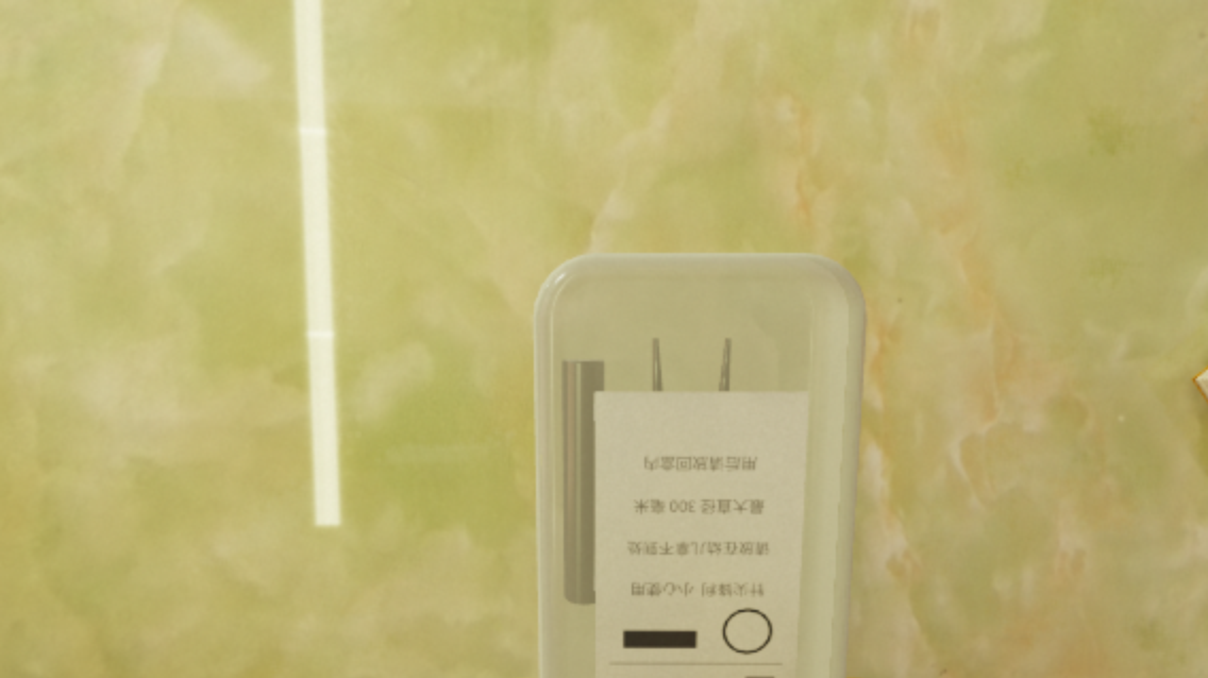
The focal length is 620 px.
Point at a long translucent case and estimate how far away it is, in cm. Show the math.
Position in the image: (664, 602)
Opposite edges: (538, 556), (852, 556)
Size in pixels = 852 - 538 = 314 px
Physical size ≈ 4.0 cm
Distance from the camera = focal length × physical size / size in pixels = 620 × 4.0 / 314 = 7.9 cm
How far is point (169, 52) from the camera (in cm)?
15.4
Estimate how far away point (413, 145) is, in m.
0.16
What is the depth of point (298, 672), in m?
0.17
